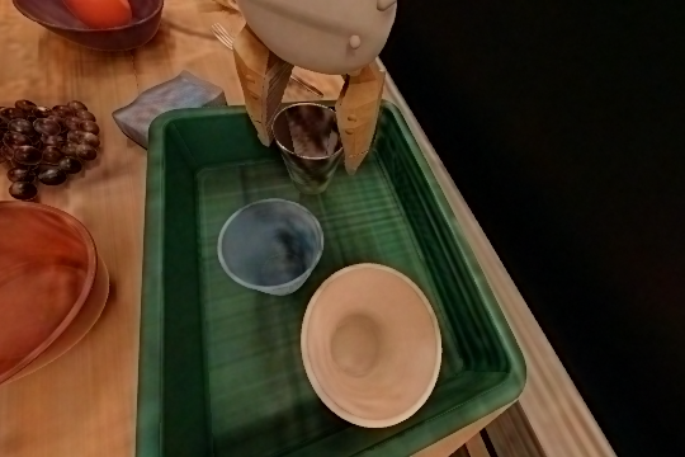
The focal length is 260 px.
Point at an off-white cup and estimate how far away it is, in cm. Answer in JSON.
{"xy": [352, 333], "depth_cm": 26.1}
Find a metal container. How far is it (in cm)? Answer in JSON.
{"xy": [303, 147], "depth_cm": 29.3}
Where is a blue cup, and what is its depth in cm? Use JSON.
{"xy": [275, 248], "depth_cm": 27.5}
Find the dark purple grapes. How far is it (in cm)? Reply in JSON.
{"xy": [57, 119], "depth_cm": 29.9}
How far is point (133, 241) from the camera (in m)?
0.27
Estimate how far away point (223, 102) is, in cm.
35.6
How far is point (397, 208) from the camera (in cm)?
34.4
